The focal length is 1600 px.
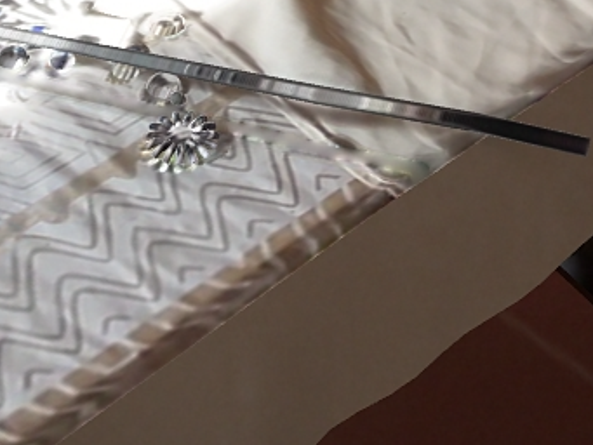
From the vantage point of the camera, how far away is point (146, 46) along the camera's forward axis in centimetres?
79.3

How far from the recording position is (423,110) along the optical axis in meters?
0.731

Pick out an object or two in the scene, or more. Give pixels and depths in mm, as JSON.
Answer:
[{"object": "round metal jewellery", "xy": [162, 138], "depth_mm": 746}]

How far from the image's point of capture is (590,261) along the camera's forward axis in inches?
53.34

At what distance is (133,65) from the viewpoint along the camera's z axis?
76.7 centimetres

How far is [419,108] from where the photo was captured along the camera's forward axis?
2.401 ft

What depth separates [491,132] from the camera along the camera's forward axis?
724mm
